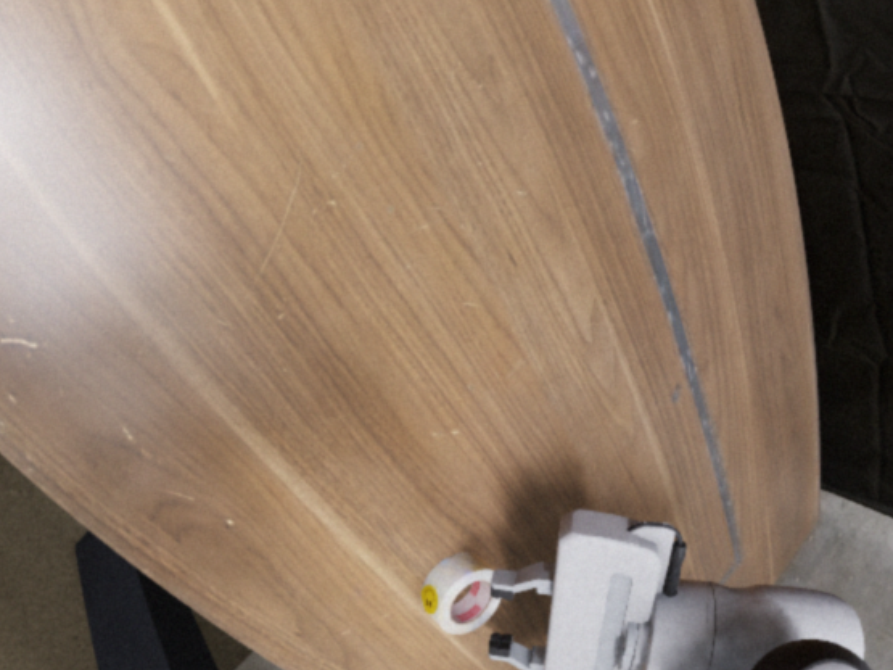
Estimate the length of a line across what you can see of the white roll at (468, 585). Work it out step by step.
Real size ≈ 6.4 cm
Endpoints: (434, 620), (489, 565)
Apparent size = √((489 - 434)² + (620 - 565)²) = 78 px
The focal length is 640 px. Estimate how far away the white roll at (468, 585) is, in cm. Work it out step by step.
Distance from the camera = focal length · real size / apparent size = 640 · 6.4 / 78 = 52.5 cm
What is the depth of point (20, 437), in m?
0.287
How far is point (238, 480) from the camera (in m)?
0.382
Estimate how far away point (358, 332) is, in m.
0.399
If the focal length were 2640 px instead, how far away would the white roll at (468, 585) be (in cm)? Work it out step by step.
Distance from the camera = focal length · real size / apparent size = 2640 · 6.4 / 78 = 216.6 cm
